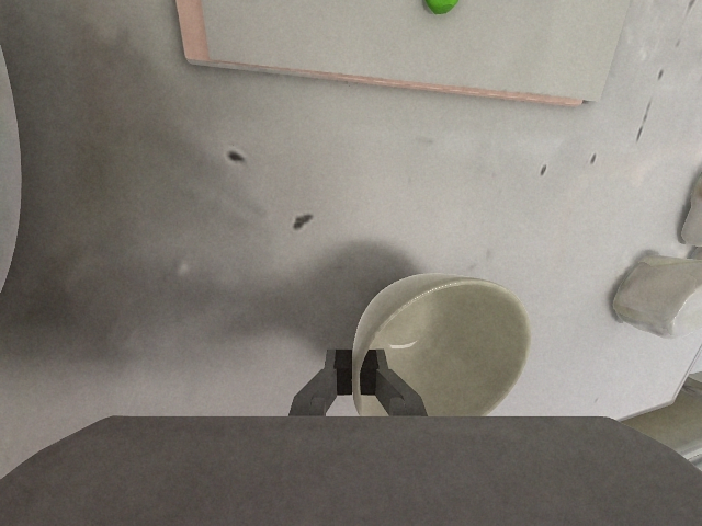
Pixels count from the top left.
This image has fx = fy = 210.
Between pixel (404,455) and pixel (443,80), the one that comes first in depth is pixel (404,455).
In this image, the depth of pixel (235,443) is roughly sixty-five millimetres.
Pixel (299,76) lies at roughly one hundred nineteen millimetres from the camera.
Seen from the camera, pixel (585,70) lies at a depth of one hundred fifty millimetres.
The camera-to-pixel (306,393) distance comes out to ninety-one millimetres.
